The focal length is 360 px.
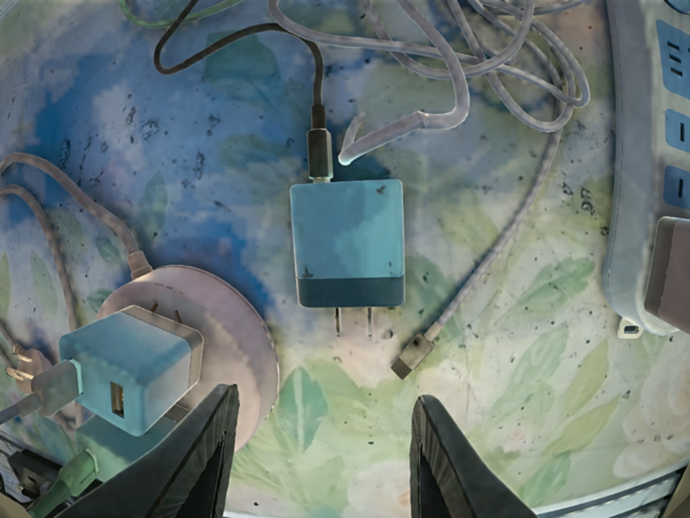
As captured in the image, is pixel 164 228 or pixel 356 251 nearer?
pixel 356 251

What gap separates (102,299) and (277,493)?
0.508 ft

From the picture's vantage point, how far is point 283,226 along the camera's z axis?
0.498 ft

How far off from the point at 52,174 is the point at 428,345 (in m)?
0.212

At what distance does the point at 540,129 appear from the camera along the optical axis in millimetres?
111

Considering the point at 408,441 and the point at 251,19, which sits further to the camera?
the point at 408,441

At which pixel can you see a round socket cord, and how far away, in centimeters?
(131, 248), 15.1 centimeters

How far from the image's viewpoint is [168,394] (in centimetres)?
11.1

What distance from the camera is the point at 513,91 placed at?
0.424 ft

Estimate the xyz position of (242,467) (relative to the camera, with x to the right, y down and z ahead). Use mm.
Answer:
(-60, 123, 182)

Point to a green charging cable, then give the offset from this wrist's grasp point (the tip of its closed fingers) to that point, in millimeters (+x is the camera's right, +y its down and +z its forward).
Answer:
(168, 23), offset (-81, -158, 37)

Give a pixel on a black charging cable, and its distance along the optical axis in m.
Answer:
(213, 47), 0.109 m

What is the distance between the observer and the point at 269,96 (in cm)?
14.2

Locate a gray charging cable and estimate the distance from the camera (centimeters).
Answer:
(373, 140), 7.5 centimeters

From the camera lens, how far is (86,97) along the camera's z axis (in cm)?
15.2

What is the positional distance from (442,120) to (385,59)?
0.268 feet

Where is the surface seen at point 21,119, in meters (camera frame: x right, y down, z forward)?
(-0.220, -0.095, 0.160)

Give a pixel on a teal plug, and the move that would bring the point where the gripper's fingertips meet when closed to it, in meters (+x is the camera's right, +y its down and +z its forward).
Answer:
(364,235), offset (0.013, -0.051, 0.024)

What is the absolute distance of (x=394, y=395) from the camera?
161mm

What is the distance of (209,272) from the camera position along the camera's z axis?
0.160 m

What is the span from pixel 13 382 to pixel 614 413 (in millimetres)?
450

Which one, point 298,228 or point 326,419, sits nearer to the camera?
point 298,228
